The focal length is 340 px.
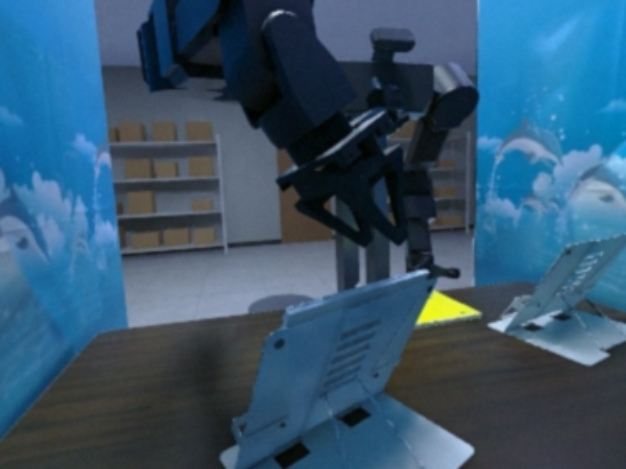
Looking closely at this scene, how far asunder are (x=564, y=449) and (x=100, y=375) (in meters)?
0.595

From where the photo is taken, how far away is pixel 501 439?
1.214ft

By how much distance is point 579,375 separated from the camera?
478mm

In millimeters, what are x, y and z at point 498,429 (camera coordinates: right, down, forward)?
(203, 210, 385)

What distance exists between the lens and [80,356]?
0.582 m

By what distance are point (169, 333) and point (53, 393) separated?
20.3cm

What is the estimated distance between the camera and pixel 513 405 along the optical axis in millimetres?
422

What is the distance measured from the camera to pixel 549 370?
1.615 ft

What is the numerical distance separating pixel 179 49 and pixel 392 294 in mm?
328

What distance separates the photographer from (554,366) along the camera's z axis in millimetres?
500

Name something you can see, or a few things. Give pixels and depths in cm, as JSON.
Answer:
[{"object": "white folding reading stand", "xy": [591, 341], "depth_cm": 56.4}]

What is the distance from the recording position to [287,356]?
272mm

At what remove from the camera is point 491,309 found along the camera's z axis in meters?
0.715

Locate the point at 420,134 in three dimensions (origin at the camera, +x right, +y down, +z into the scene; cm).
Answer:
(30.6, -28.8, 96.1)

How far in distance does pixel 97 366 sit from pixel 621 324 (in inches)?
35.12

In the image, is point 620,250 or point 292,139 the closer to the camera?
point 292,139

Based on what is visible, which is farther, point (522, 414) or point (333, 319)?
point (522, 414)

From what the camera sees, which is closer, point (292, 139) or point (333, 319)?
point (292, 139)
